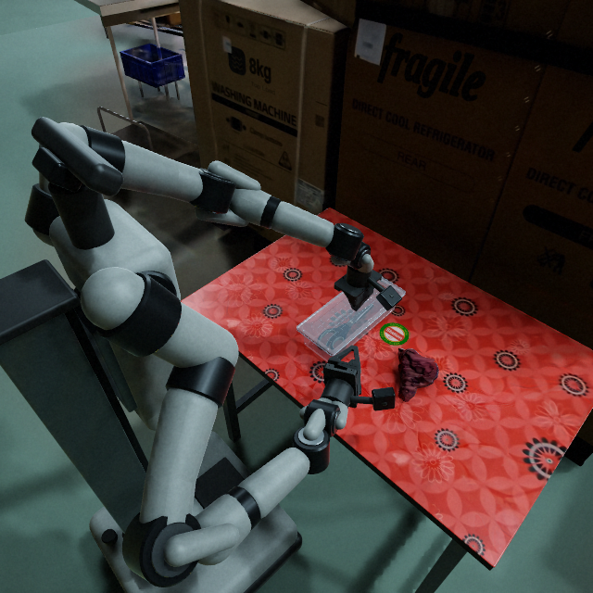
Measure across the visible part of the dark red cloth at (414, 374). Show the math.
Physical size ≈ 8.5 cm
Endpoints: (400, 375), (438, 374)
Size in pixels = √((438 − 400)² + (375 − 374)²) = 38 px
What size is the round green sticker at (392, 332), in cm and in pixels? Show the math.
Physical size ≈ 7.5 cm
Endpoints: (380, 327), (407, 340)
Size in pixels = √((407 − 380)² + (340 − 327)²) = 30 px
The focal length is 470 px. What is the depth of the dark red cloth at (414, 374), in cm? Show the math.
Depth = focal length × physical size ÷ size in pixels = 470 × 8.5 ÷ 38 = 105.1 cm
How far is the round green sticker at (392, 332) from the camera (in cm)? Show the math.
Depth = focal length × physical size ÷ size in pixels = 470 × 7.5 ÷ 30 = 117.5 cm
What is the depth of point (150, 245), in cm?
66.1
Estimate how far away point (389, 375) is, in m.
1.107
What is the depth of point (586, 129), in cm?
114.4
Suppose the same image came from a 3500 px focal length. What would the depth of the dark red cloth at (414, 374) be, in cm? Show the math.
Depth = focal length × physical size ÷ size in pixels = 3500 × 8.5 ÷ 38 = 782.9 cm
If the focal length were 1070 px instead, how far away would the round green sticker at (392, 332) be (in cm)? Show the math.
Depth = focal length × physical size ÷ size in pixels = 1070 × 7.5 ÷ 30 = 267.5 cm
